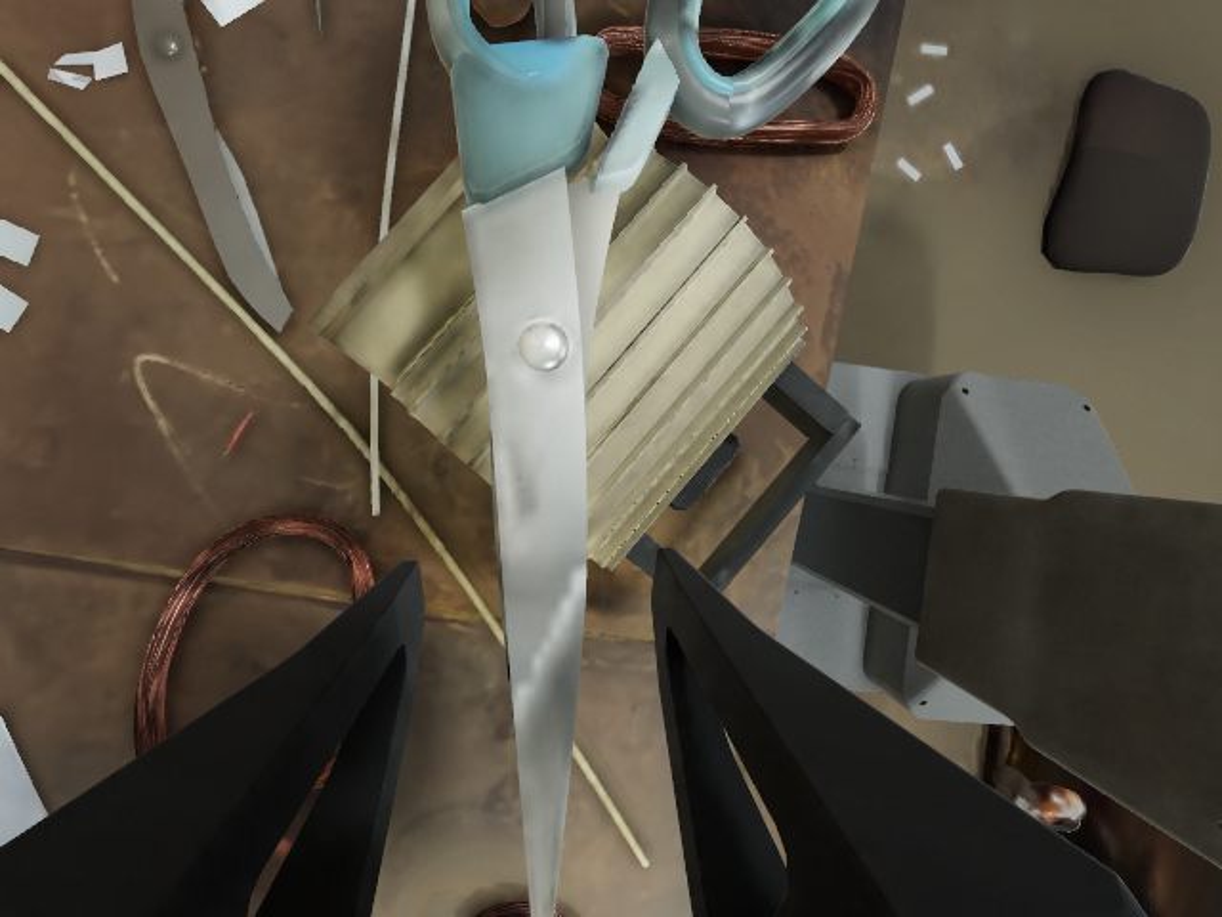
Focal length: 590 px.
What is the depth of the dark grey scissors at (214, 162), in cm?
24.6
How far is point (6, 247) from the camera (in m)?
0.261
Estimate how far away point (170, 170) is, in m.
0.269
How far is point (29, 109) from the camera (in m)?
0.262
